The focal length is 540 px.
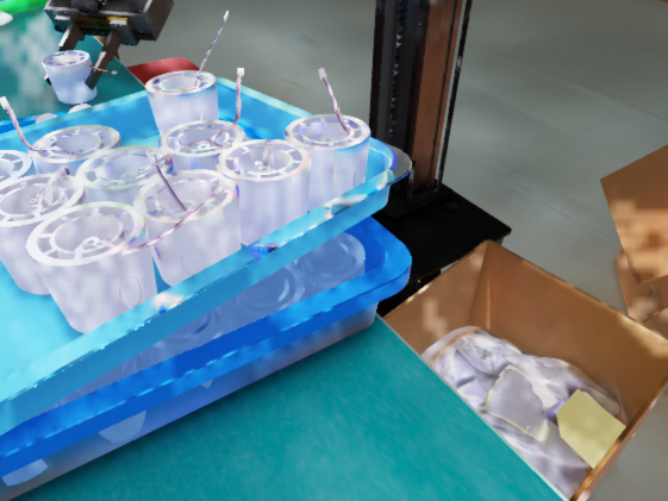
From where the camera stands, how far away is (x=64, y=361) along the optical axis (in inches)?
9.28

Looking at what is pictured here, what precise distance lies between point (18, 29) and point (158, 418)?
0.921 metres

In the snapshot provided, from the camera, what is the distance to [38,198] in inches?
12.34

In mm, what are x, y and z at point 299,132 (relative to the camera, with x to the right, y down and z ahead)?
(-25, -84, 384)

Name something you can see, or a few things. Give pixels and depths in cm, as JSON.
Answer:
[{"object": "fan housing", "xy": [83, 267], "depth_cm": 25.4}, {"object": "blue tray", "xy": [80, 438], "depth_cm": 28.0}]

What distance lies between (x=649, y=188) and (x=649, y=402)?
25.88 inches

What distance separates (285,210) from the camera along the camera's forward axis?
0.331 metres

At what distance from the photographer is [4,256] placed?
0.973 feet

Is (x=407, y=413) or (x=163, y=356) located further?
(x=407, y=413)

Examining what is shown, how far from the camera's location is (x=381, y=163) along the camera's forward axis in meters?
0.392

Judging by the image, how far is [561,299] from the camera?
103.5 cm

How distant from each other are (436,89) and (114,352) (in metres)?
0.984

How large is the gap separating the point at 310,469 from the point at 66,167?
0.792 ft

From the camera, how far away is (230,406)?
362mm

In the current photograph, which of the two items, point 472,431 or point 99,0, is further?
point 99,0

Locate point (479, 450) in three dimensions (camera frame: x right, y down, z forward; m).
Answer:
(0.092, 0.127, 0.340)

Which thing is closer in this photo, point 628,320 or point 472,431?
point 472,431

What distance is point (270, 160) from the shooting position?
1.134 feet
